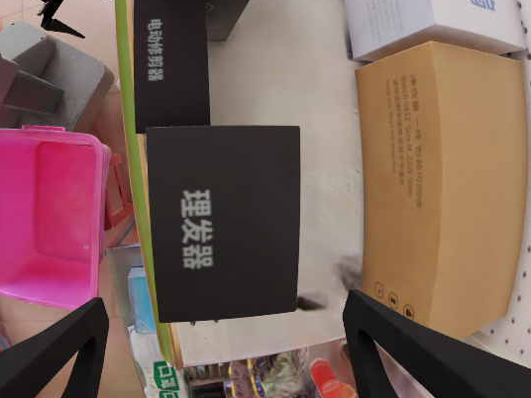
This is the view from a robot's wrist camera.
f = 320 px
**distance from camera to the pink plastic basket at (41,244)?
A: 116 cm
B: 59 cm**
A: 116 cm

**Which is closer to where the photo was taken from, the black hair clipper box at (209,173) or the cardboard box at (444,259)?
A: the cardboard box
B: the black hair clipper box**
B: the black hair clipper box

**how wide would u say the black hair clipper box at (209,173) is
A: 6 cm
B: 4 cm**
A: 6 cm

